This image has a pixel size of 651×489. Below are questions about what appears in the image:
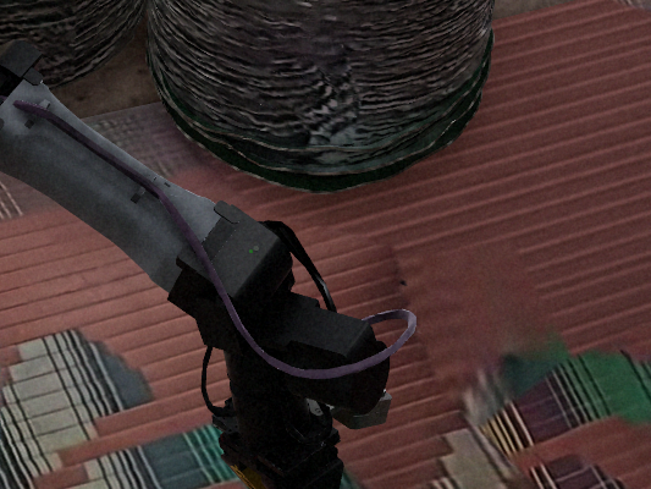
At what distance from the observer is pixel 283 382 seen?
1.807 metres

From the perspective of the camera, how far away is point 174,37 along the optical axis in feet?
7.092

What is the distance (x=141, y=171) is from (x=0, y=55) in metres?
0.136

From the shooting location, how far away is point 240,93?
2.130m

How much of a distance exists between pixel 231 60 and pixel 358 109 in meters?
0.121

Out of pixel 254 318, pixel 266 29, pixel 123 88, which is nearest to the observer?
pixel 254 318

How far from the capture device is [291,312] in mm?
1773

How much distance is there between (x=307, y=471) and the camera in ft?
6.033

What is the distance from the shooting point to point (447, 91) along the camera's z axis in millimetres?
2164

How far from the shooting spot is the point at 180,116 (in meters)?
2.187

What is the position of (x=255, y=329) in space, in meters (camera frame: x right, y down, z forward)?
(-0.052, 0.063, 1.768)

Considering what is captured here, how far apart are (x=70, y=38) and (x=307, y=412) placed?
0.508m

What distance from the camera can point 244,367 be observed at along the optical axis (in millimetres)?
1795

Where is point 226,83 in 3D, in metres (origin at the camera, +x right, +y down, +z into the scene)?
(-0.089, -0.144, 2.132)

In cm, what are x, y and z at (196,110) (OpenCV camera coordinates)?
(-11.8, -12.2, 216.8)

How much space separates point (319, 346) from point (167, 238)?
0.136m

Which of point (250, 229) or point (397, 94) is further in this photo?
point (397, 94)

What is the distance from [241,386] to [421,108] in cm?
43.9

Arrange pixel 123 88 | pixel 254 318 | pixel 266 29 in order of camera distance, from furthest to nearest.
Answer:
pixel 123 88 → pixel 266 29 → pixel 254 318

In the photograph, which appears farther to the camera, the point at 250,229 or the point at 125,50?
the point at 125,50

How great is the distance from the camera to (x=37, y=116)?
173.9 cm

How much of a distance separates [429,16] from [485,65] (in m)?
0.135

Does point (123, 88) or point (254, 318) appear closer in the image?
point (254, 318)
